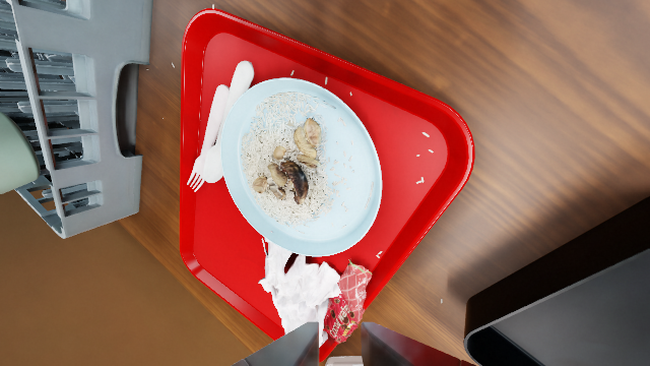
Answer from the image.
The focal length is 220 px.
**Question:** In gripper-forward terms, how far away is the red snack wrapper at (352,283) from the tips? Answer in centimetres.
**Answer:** 18.0 centimetres along the approach axis.

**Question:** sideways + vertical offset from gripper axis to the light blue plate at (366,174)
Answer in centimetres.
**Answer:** To center the light blue plate at (366,174) on the tool axis, the gripper moves 3.4 centimetres right and 6.4 centimetres up.

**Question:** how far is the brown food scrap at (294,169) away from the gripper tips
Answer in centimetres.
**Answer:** About 15.5 centimetres from the brown food scrap at (294,169).

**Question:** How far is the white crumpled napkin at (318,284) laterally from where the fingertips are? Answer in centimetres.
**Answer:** 1.3 centimetres left.

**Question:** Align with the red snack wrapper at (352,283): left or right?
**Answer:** Right.

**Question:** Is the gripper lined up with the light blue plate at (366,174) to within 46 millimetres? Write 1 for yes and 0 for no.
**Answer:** 0

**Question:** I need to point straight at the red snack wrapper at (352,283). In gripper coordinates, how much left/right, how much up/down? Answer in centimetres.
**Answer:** The alignment correction needed for the red snack wrapper at (352,283) in the gripper's own frame is 2.7 centimetres right and 5.6 centimetres down.

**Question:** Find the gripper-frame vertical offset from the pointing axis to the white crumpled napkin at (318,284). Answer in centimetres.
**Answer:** The up/down move of the end effector in its own frame that lines it up with the white crumpled napkin at (318,284) is 6.3 centimetres down.

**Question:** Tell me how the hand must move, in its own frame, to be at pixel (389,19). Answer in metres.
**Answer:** Measured from the fingertips in the tool frame, pixel (389,19) lies 0.044 metres right, 0.177 metres up and 0.083 metres forward.

